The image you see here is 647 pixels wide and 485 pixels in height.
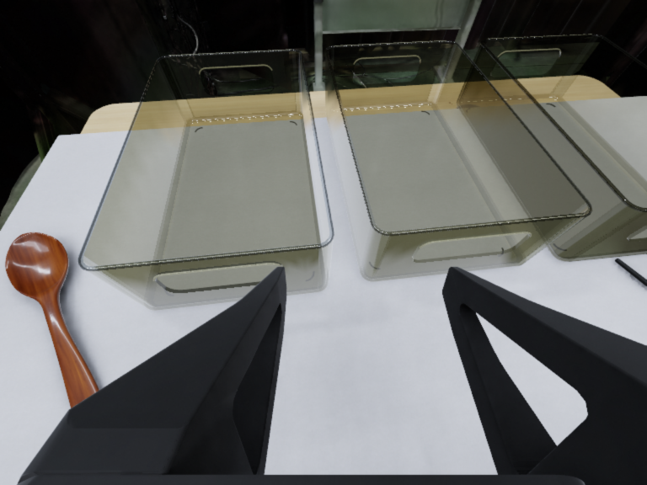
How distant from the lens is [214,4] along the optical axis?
4.432 feet

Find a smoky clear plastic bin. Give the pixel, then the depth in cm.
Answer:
(492, 200), 28.3 cm

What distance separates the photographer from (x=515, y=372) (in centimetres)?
20.5

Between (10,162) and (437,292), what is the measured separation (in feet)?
5.565

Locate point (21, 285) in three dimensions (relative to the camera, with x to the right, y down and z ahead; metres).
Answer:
(-0.246, 0.035, 0.229)

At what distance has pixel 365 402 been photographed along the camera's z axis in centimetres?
19.4

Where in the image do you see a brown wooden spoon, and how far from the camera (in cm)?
[36,259], 24.4 cm

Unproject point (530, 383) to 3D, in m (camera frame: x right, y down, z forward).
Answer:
(0.148, 0.101, 0.202)

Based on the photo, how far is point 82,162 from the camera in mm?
321

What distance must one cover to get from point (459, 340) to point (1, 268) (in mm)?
363

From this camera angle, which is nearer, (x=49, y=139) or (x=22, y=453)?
(x=22, y=453)

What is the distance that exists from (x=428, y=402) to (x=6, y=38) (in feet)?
4.310

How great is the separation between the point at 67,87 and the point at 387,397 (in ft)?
4.948

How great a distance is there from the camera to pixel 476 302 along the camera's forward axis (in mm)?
91

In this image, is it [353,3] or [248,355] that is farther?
[353,3]

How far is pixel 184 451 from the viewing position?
0.037m

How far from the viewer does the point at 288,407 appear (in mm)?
192

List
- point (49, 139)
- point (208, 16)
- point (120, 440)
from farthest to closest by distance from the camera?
point (208, 16) → point (49, 139) → point (120, 440)

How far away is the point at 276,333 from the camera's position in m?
0.098
